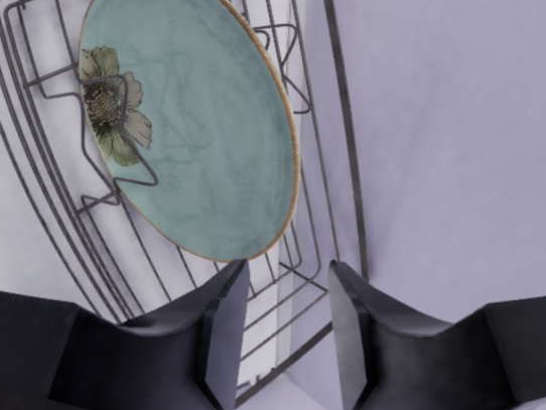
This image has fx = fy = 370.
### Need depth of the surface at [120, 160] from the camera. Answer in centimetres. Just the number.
29.0

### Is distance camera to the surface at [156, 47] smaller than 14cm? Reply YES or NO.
NO

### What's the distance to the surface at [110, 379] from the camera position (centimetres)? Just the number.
4.3

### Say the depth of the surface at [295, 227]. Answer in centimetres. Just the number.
49.8

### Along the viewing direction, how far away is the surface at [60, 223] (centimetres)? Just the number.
22.2

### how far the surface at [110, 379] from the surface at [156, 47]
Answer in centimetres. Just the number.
21.0

